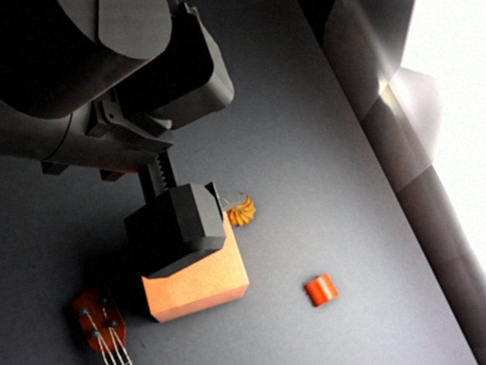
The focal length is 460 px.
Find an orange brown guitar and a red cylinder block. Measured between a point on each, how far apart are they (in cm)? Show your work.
Orange brown guitar: pixel (95, 306), depth ≈ 51.9 cm
Red cylinder block: pixel (316, 291), depth ≈ 54.4 cm
Offset in the image plane ≈ 25.4 cm
Depth offset = 54.4 - 51.9 = 2.5 cm
Straight-line distance = sqrt(offset in the image plane^2 + depth offset^2) = sqrt(25.4^2 + 2.5^2) = 25.5 cm
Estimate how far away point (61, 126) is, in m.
0.234
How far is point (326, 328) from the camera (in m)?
0.542
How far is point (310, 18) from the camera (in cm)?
118.2
